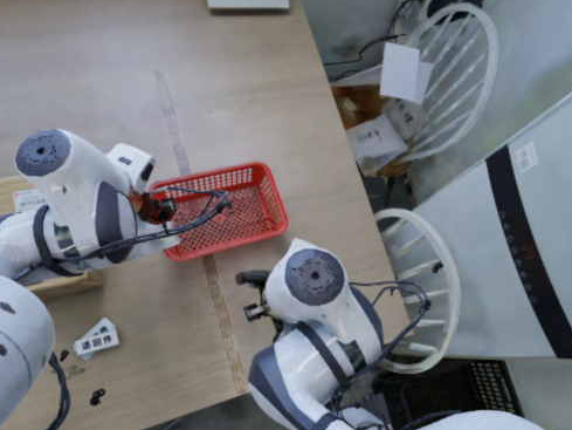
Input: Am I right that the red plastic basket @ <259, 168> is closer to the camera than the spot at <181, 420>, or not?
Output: Yes
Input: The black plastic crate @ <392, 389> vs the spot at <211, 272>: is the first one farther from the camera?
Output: Yes
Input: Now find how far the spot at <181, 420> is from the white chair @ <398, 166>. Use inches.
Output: 51.1 in
